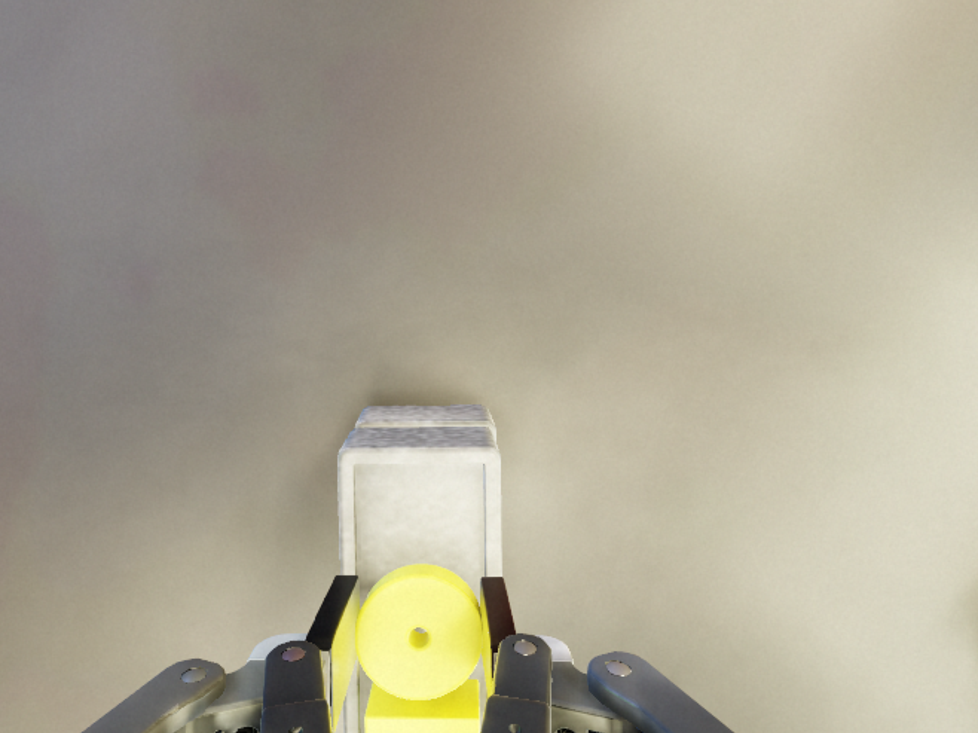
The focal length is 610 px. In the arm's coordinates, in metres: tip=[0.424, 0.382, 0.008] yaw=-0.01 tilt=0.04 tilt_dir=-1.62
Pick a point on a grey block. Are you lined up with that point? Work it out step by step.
Grey block: pixel (412, 420)
Going straight down, the gripper lands at: (420, 592)
Offset right in the image ~ -0.003 m
Offset up in the image ~ 0.047 m
Image right, in the arm's axes = (cos(yaw), sin(yaw)) = (cos(-0.01), sin(-0.01)) = (1.000, -0.010)
Image up, in the arm's axes = (-sin(yaw), cos(yaw)) = (0.010, 1.000)
Move = offset right * image right + offset up * image up = -0.003 * (1.000, -0.010) + 0.047 * (0.010, 1.000) = (-0.003, 0.047) m
Target = tip + move = (0.424, 0.382) + (-0.003, 0.047) = (0.421, 0.429) m
Length of the move = sqrt((-0.003)**2 + 0.047**2) = 0.047 m
Lined up (within 0.02 m)? 0.047 >= 0.02, so no
